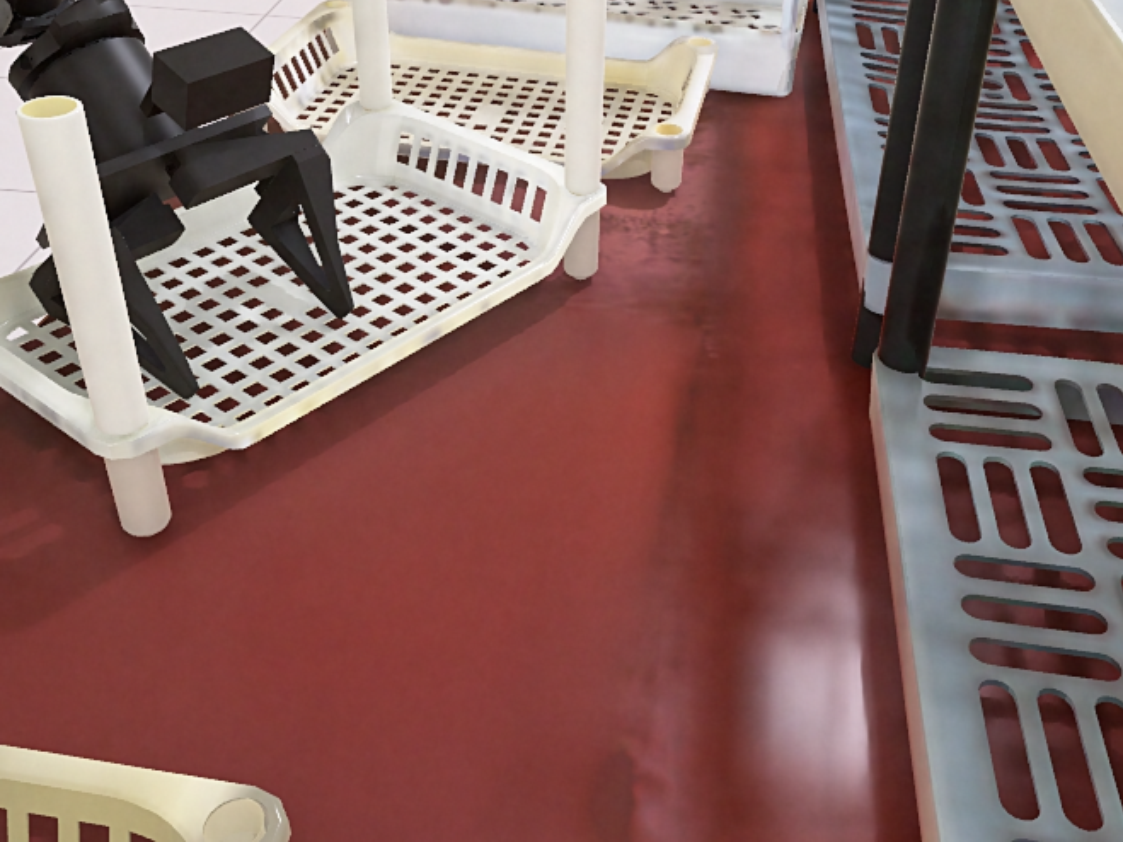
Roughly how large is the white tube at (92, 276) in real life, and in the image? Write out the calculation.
True span ≈ 12.8 cm
Edge pixels: (46, 97), (132, 432)
Apparent span = √((132 − 46)² + (432 − 97)²) = 346 px
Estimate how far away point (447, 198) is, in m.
0.719
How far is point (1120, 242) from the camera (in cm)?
62.9
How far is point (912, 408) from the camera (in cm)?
52.9
